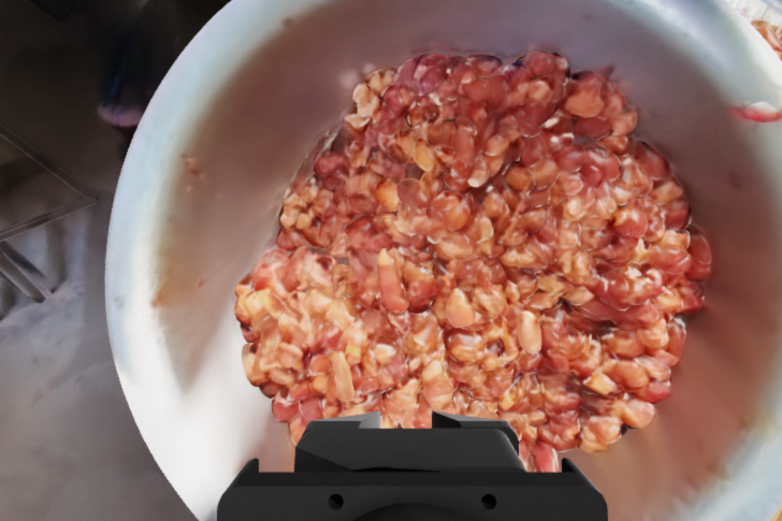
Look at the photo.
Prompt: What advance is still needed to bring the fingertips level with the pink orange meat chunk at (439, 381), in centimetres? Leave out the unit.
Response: 8.0

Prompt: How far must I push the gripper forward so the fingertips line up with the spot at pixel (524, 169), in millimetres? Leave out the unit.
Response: 73

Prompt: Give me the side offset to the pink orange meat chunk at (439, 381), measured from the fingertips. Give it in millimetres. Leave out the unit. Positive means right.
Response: 28

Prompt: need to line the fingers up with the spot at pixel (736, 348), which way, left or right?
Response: right

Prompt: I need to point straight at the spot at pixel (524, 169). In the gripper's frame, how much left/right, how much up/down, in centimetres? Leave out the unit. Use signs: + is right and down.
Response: (9.5, -16.1)

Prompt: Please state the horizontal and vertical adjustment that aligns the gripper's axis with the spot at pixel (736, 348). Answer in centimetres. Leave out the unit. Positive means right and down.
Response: (24.0, -2.5)

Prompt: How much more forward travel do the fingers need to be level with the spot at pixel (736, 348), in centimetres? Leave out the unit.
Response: 5.7

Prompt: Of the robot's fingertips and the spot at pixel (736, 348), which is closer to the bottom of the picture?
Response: the robot's fingertips

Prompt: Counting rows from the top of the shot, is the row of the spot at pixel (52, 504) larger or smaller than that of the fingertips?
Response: larger

